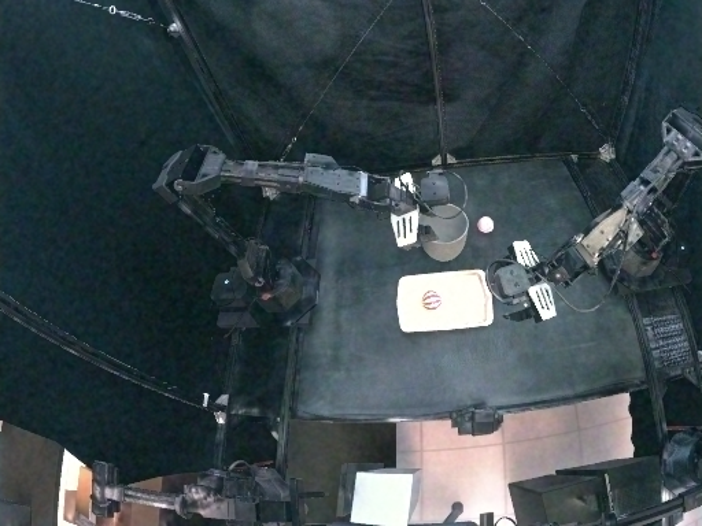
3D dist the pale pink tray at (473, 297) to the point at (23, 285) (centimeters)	89.4
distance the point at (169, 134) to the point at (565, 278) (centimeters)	86.0
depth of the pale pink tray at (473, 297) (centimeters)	77.1
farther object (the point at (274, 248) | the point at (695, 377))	point at (274, 248)
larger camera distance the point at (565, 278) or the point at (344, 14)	point at (344, 14)
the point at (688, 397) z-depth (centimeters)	55.0
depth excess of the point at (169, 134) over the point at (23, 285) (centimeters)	33.7
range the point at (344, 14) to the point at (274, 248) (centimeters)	68.3
